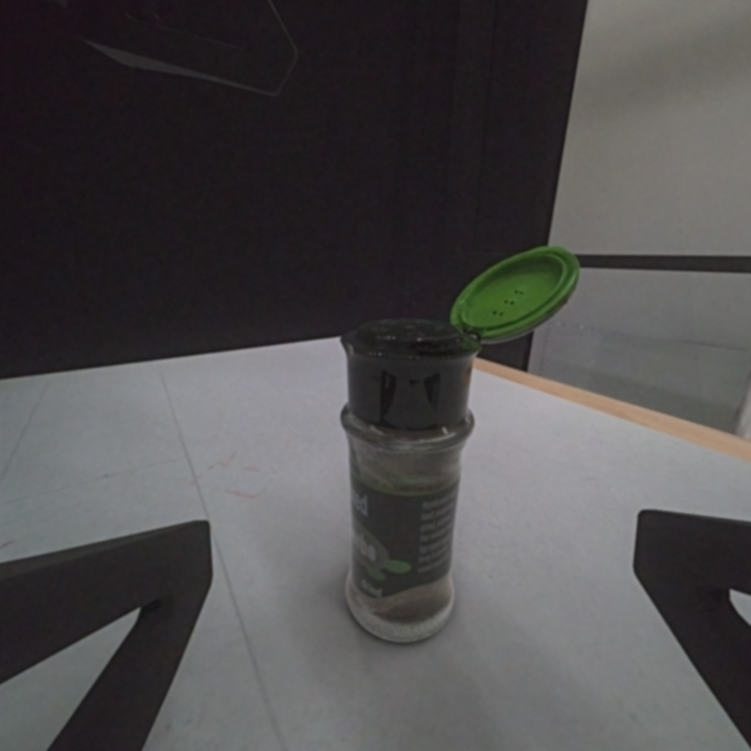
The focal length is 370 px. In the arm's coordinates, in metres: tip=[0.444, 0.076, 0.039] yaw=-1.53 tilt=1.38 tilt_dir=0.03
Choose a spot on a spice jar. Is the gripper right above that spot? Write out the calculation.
Spice jar: at (411, 527)
Going straight down, the gripper lands at: (408, 742)
Gap right in the picture: about 0.002 m
Gap up in the picture: about 0.027 m
Picture right, in the arm's axes = (cos(yaw), sin(yaw)) = (cos(-1.53), sin(-1.53)) = (0.041, -0.999)
Picture up, in the arm's axes = (-sin(yaw), cos(yaw)) = (0.999, 0.041)
Move = gap right * picture right + gap up * picture up = 0.002 * (0.041, -0.999) + 0.027 * (0.999, 0.041) = (0.027, -0.001) m
New position = tip + move = (0.444, 0.076) + (0.027, -0.001) = (0.471, 0.075) m
Distance to move = sqrt(0.027^2 + (-0.001)^2) = 0.027 m
Lined up (within 0.02 m)? 0.027 >= 0.02, so no
